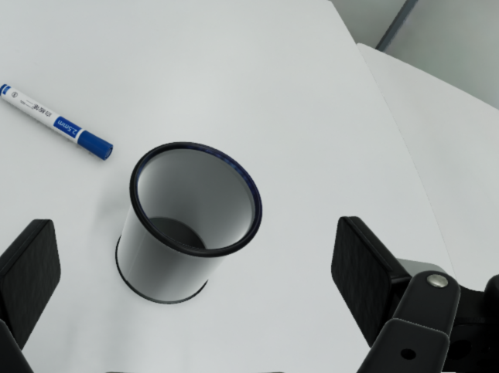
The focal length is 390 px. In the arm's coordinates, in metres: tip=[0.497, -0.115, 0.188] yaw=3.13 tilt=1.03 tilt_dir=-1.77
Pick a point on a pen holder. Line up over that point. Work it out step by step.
Pen holder: at (200, 202)
Spot straight below the gripper: (120, 350)
Error right in the picture ≈ 0.050 m
Error up in the picture ≈ 0.120 m
Picture right, in the arm's axes = (cos(yaw), sin(yaw)) = (cos(3.13), sin(3.13)) = (-1.000, 0.012)
Picture up, in the arm's axes = (-sin(yaw), cos(yaw)) = (-0.012, -1.000)
Move = error right × picture right + error up × picture up = 0.050 × (-1.000, 0.012) + 0.120 × (-0.012, -1.000) = (-0.051, -0.119) m
Goal = tip + move = (0.497, -0.115) + (-0.051, -0.119) = (0.446, -0.234) m
Length of the move = √((-0.051)² + (-0.119)²) = 0.129 m
Lined up before moving (within 0.02 m)? 0.129 ≥ 0.02, so no
